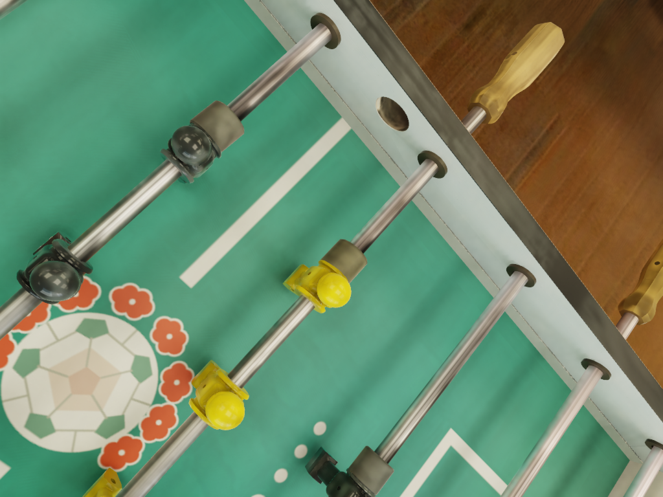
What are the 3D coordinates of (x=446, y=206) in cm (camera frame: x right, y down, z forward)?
(11.7, -4.3, 47.7)

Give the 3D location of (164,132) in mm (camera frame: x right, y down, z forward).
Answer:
(-150, -104, 418)

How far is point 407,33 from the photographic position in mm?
1355

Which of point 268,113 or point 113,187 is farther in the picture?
point 268,113

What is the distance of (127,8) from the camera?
0.406m

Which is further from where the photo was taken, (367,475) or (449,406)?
(449,406)

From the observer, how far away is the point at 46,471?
1.272 feet

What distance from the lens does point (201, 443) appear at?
1.421 feet

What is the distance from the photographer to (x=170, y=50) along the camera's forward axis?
41.9 centimetres

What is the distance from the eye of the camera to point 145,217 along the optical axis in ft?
1.355

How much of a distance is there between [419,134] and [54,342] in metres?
0.359

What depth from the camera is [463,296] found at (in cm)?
53.8

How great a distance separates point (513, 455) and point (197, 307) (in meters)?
0.420

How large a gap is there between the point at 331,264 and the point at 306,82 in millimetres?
198

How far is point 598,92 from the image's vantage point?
1.633 metres

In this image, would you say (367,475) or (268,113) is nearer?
(367,475)

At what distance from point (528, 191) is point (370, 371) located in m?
1.235

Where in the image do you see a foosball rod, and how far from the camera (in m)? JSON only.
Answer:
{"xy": [637, 488], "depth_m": 0.531}
